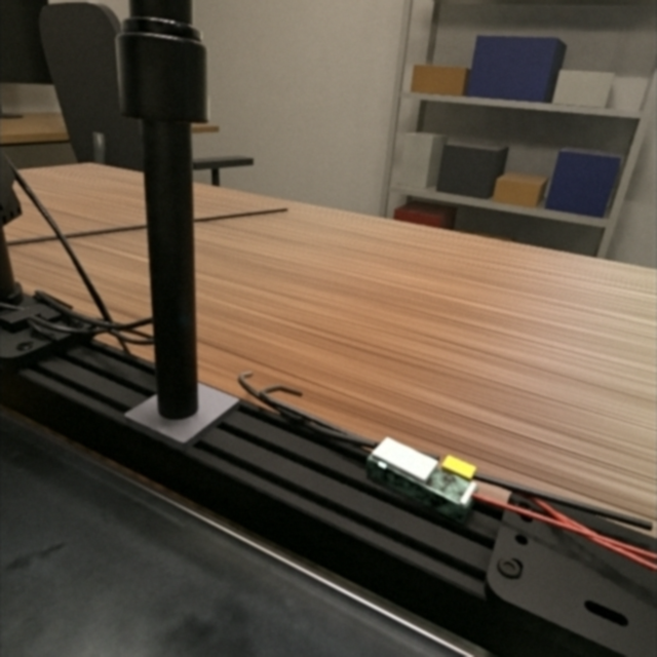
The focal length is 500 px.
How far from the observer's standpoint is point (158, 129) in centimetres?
22.5

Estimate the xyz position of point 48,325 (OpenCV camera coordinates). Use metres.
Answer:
(-0.184, -0.002, 0.332)

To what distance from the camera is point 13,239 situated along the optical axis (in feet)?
2.246

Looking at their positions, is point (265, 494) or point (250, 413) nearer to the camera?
point (265, 494)

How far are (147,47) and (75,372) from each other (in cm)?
21.0

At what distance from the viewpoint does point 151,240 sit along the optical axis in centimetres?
24.6

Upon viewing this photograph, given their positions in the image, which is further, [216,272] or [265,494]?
[216,272]

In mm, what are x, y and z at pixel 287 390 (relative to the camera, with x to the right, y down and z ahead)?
(-28, 42, 344)

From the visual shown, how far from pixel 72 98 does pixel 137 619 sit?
190.3 cm

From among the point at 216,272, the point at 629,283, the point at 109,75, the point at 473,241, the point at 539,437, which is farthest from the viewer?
the point at 109,75

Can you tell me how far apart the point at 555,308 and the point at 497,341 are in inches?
5.65

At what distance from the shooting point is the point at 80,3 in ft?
4.725

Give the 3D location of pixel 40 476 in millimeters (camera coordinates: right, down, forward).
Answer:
(-143, 74, 250)

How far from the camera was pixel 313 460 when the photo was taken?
0.898 ft

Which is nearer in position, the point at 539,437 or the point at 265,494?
the point at 265,494

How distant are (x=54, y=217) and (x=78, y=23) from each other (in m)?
1.040

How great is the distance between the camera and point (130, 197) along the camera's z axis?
0.964m

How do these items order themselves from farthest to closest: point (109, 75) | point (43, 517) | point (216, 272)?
point (109, 75) > point (216, 272) > point (43, 517)

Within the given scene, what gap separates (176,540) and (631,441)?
326mm

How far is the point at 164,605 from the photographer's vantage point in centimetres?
19.4

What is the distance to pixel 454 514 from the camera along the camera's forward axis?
0.793ft

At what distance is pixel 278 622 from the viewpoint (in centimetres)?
19.2

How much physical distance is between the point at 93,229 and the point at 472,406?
0.624 m
